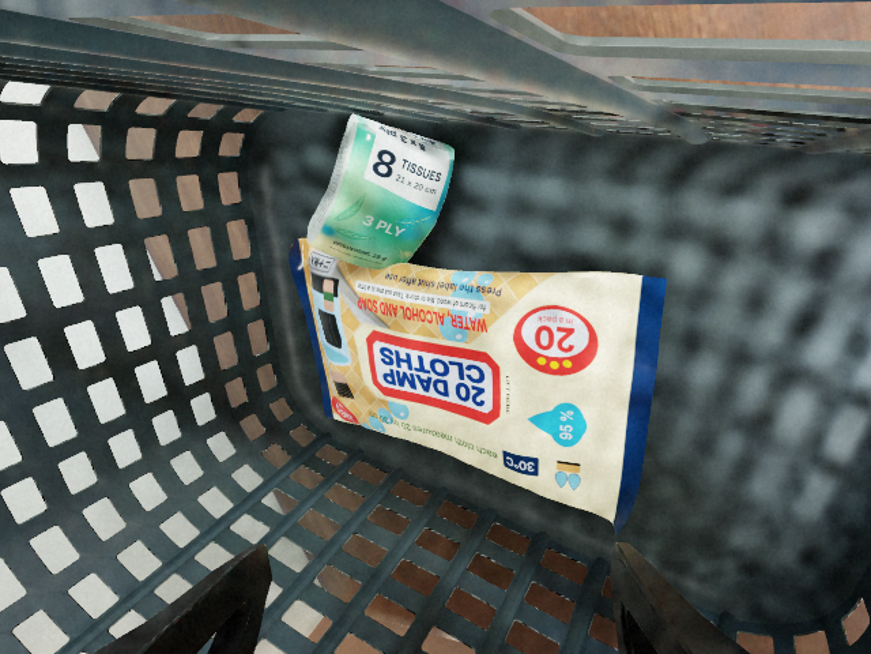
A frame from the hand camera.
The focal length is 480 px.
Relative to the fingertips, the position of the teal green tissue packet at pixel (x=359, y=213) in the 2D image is higher.
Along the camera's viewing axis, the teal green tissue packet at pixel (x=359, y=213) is 9 inches out.
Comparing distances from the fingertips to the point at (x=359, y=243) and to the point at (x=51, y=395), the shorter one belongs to the point at (x=359, y=243).
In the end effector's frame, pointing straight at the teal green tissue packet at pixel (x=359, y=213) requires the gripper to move up.
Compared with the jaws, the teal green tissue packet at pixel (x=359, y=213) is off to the left.
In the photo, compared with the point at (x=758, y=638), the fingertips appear higher.
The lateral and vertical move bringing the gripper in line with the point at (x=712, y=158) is 4 inches right and 4 inches up.
